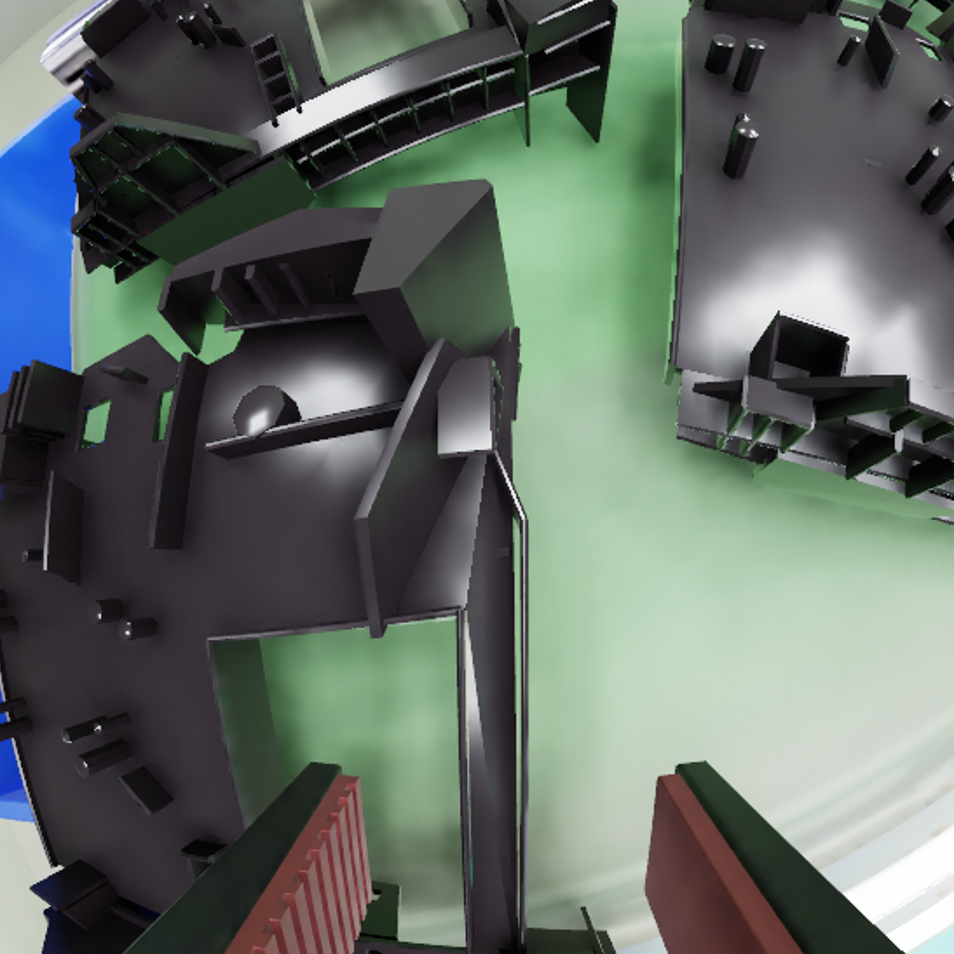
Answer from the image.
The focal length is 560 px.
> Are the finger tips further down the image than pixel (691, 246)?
Yes.
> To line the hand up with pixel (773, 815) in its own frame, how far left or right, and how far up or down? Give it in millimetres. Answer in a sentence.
The in-plane displacement from the gripper axis to pixel (773, 815) amounts to 76 mm right and 41 mm down.
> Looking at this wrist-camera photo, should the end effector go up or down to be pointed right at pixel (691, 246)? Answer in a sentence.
As shown by the wrist cam, the gripper reaches pixel (691, 246) in aim by moving up.
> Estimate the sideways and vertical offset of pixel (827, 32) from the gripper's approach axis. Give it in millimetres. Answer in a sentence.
The in-plane displacement from the gripper axis to pixel (827, 32) amounts to 94 mm right and 183 mm up.
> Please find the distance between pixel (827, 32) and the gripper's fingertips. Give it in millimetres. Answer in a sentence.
From the fingertips, the distance to pixel (827, 32) comes to 208 mm.
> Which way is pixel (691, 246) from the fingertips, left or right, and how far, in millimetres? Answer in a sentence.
Measured sideways from the fingers, the position of pixel (691, 246) is 40 mm right.
